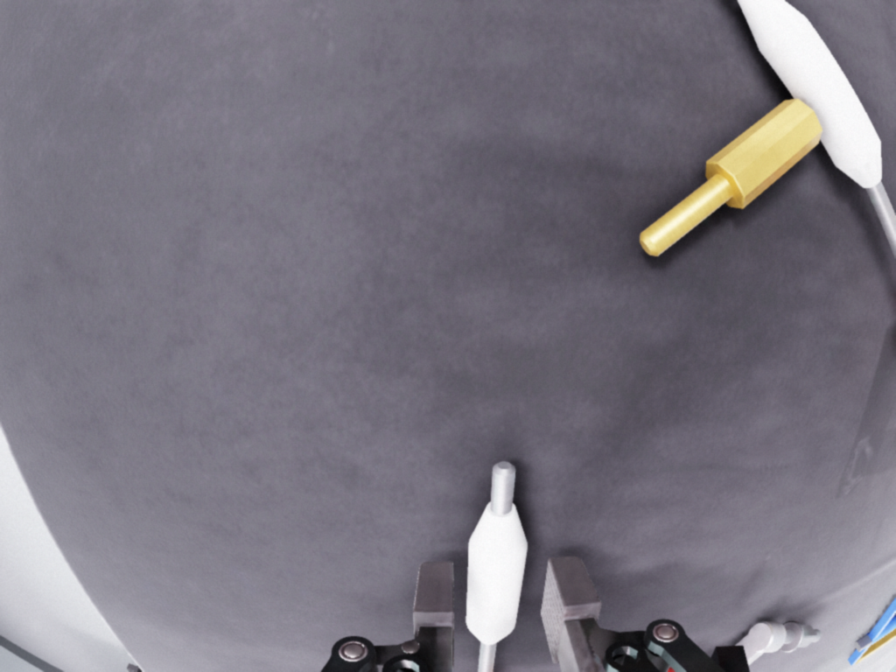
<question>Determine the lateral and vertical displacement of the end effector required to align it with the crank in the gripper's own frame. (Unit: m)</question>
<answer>right: 0.131 m, down: 0.065 m</answer>
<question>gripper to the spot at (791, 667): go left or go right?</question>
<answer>right</answer>
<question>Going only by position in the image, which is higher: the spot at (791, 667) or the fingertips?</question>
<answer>the fingertips</answer>
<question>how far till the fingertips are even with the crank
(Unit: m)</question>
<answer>0.014 m</answer>
